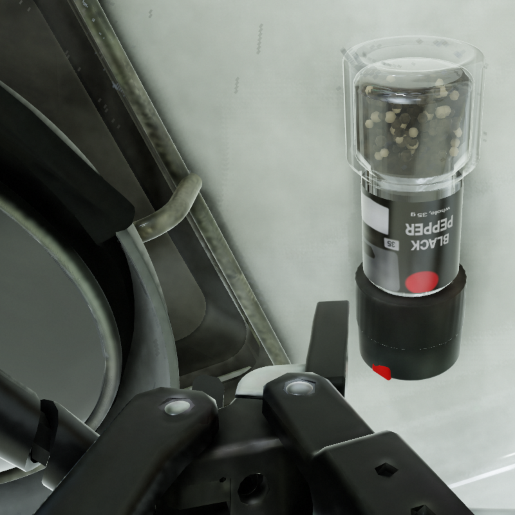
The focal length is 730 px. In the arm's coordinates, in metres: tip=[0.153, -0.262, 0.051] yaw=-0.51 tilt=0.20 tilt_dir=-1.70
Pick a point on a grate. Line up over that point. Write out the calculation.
Grate: pixel (135, 91)
Going straight down, the gripper lands at: (424, 194)
Error right in the picture ≈ -0.093 m
Error up in the picture ≈ 0.023 m
Picture right, in the arm's axes = (cos(yaw), sin(yaw)) = (cos(-0.51), sin(-0.51)) = (0.873, -0.488)
Picture up, in the arm's axes = (-sin(yaw), cos(yaw)) = (0.488, 0.873)
Move = error right * picture right + error up * picture up = -0.093 * (0.873, -0.488) + 0.023 * (0.488, 0.873) = (-0.070, 0.065) m
New position = tip + move = (0.153, -0.262) + (-0.070, 0.065) = (0.083, -0.197) m
Distance to move = sqrt((-0.070)^2 + 0.065^2) = 0.096 m
Lined up before moving (within 0.02 m)? 0.096 >= 0.02, so no
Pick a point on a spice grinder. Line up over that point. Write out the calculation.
Spice grinder: pixel (394, 121)
Going straight down, the gripper lands at: (424, 194)
Error right in the picture ≈ -0.011 m
Error up in the picture ≈ 0.026 m
Picture right, in the arm's axes = (cos(yaw), sin(yaw)) = (cos(-0.51), sin(-0.51)) = (0.873, -0.488)
Picture up, in the arm's axes = (-sin(yaw), cos(yaw)) = (0.488, 0.873)
Move = error right * picture right + error up * picture up = -0.011 * (0.873, -0.488) + 0.026 * (0.488, 0.873) = (0.003, 0.028) m
New position = tip + move = (0.153, -0.262) + (0.003, 0.028) = (0.156, -0.234) m
Distance to move = sqrt(0.003^2 + 0.028^2) = 0.028 m
Lined up before moving (within 0.02 m)? 0.028 >= 0.02, so no
